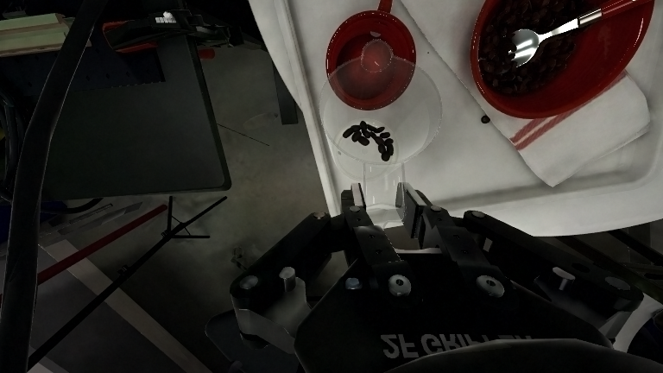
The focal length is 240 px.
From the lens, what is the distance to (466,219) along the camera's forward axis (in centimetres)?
11.5

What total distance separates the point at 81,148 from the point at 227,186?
7.60 inches

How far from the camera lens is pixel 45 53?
26.6 centimetres

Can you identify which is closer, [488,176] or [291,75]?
[291,75]

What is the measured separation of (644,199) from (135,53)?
2.387 feet

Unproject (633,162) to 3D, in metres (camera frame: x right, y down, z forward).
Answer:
(0.421, -0.033, 0.328)

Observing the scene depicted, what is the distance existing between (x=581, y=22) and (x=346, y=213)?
1.084 ft

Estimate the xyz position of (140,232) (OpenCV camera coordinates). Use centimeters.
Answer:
(-111.1, 26.8, 136.8)

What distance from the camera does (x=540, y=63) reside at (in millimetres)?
287

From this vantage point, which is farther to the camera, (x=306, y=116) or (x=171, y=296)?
(x=171, y=296)

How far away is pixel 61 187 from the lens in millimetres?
341

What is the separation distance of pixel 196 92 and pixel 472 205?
40.6cm

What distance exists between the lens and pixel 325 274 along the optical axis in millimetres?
1408

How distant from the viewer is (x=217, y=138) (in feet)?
1.019

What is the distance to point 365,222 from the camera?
0.112 m

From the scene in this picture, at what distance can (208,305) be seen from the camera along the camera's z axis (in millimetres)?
1577

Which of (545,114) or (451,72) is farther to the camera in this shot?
(451,72)
